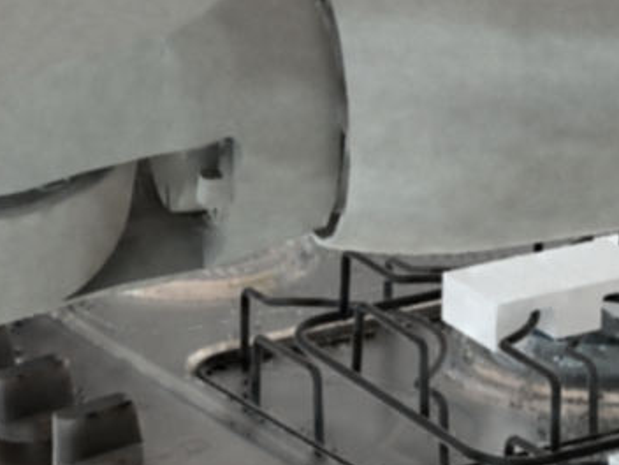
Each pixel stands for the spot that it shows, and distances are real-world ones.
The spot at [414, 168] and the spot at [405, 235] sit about 0.03 m from each other.
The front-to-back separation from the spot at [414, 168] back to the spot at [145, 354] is 0.86 m.
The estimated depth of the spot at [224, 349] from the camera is 2.33 m.
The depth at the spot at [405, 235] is 1.47 m.
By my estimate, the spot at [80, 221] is 1.43 m from the camera.
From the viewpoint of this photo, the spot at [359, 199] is 1.46 m away.
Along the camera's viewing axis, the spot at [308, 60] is 1.45 m out.
